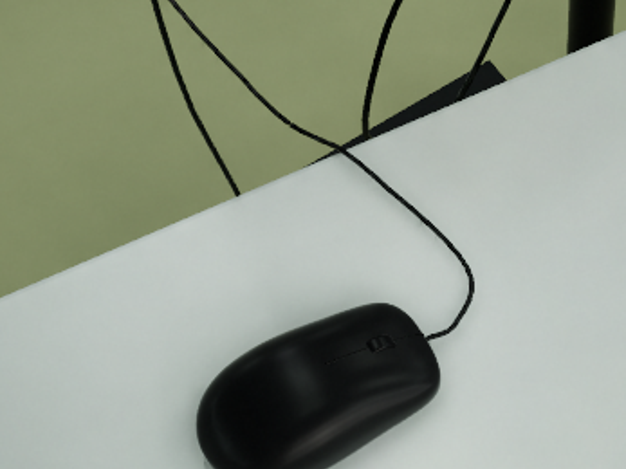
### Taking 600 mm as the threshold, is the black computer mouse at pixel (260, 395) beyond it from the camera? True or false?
true

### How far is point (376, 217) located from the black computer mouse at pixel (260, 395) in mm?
122

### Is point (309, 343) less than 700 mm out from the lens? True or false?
false

